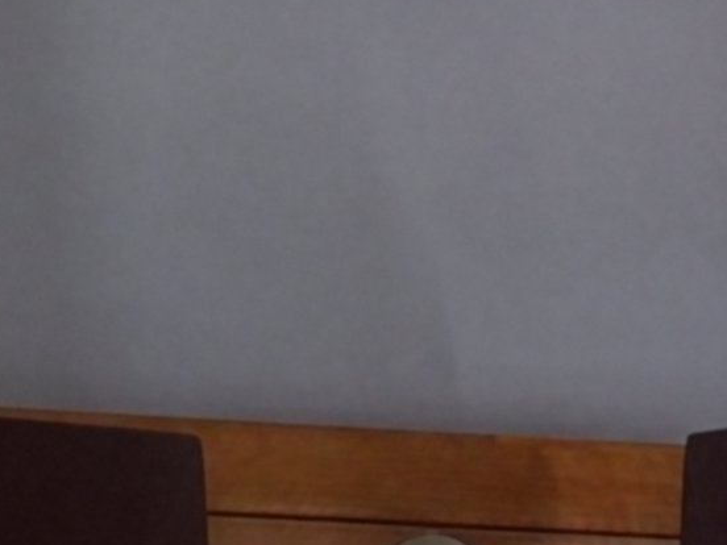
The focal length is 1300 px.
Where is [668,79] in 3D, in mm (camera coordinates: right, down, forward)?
(38, -24, 160)

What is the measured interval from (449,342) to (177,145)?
0.042m

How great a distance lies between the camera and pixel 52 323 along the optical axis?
0.506 feet

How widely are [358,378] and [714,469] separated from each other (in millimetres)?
73

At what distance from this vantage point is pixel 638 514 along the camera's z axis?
12.2 centimetres

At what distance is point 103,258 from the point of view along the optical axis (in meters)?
0.157

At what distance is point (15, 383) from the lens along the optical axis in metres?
0.152

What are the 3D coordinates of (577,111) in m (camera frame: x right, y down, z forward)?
(0.026, -0.020, 0.159)

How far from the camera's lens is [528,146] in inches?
6.21

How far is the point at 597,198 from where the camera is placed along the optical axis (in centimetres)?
15.5

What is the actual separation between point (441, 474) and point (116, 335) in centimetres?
4.8

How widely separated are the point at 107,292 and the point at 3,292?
1.2 centimetres

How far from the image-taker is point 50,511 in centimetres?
6.4

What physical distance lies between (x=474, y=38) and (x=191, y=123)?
0.037 metres

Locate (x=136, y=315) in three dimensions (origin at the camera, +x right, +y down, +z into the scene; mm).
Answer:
(-26, 5, 154)

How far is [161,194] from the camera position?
15.9 cm

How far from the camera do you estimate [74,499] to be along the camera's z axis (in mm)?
67

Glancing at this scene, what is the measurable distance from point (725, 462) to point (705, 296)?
76 millimetres
